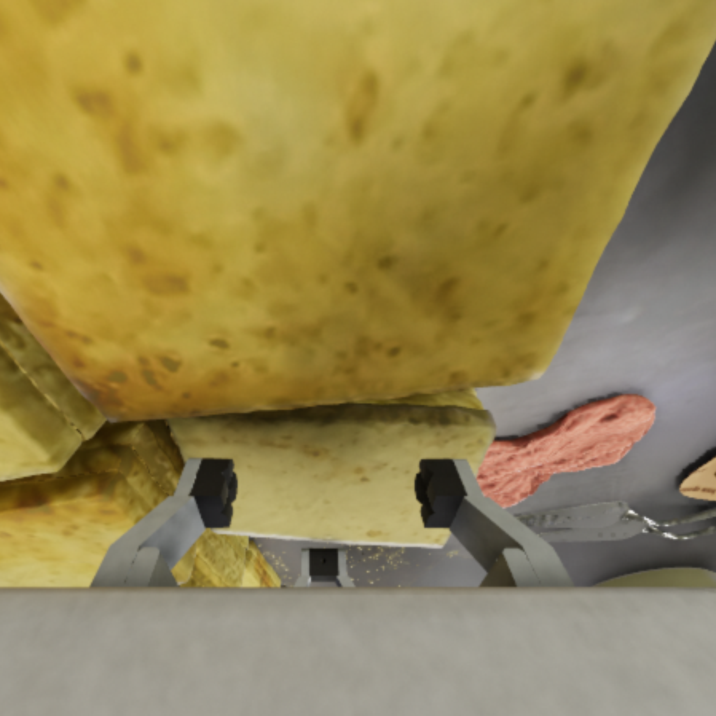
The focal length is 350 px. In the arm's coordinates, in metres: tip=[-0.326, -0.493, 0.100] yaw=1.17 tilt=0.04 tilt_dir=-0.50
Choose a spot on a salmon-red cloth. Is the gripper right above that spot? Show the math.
Salmon-red cloth: pixel (611, 428)
Where the gripper would land: (321, 301)
Gap right in the image: about 0.237 m
Gap up in the image: about -0.101 m
Image right, in the arm's axes = (cos(yaw), sin(yaw)) = (cos(1.17), sin(1.17)) = (0.390, 0.921)
Image up, in the arm's axes = (-sin(yaw), cos(yaw)) = (-0.921, 0.390)
Move = gap right * image right + gap up * image up = 0.237 * (0.390, 0.921) + (-0.101) * (-0.921, 0.390) = (0.185, 0.179) m
Goal = tip + move = (-0.326, -0.493) + (0.185, 0.179) = (-0.141, -0.314) m
Length of the move = sqrt(0.185^2 + 0.179^2) = 0.257 m
Lined up (within 0.02 m)? 0.257 >= 0.02, so no
